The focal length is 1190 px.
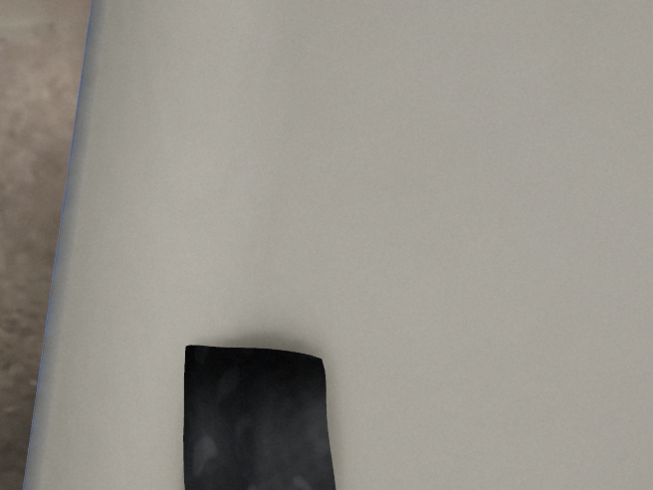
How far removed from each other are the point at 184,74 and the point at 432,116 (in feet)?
0.191

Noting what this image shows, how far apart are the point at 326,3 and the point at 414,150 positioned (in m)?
0.041

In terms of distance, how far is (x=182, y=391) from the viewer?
0.267m

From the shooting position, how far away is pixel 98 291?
27.0cm

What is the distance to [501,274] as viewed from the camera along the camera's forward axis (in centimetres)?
26.9

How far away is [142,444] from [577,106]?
4.93 inches

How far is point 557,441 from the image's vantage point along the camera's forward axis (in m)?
0.263

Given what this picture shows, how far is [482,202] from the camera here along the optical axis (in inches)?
10.72

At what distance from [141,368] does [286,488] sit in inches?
1.65

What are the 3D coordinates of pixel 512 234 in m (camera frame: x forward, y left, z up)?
(0.271, -0.042, 0.002)

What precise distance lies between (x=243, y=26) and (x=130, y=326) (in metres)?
0.075

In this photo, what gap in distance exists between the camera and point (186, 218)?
0.273 meters

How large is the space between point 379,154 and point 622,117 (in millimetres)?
57

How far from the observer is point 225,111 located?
278 millimetres

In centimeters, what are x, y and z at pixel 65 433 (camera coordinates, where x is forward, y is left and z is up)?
(26.5, 5.8, -4.2)

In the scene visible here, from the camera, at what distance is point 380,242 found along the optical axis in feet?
0.892

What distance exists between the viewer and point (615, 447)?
0.262m

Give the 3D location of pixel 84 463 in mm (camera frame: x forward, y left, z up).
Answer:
(264, 54, -48)
